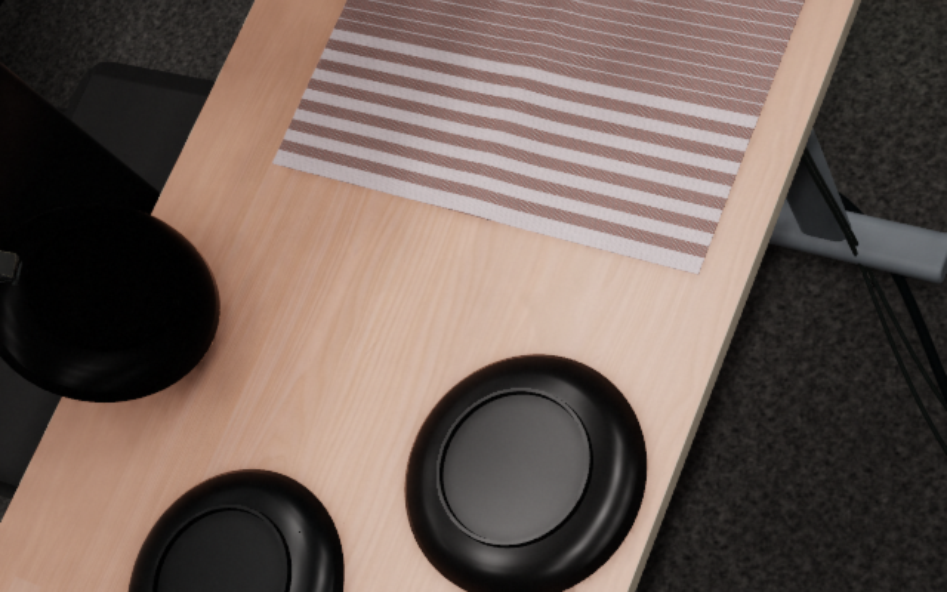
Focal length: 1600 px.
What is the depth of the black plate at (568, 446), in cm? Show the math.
Real size ~ 20.6 cm
Opposite edges: (405, 472), (646, 472)
Size in the image = 646 - 405 = 241 px
Depth = focal length * real size / size in the image = 1600 * 20.6 / 241 = 136.8 cm
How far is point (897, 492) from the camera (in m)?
1.77
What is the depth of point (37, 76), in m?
2.52
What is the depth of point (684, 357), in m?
1.31
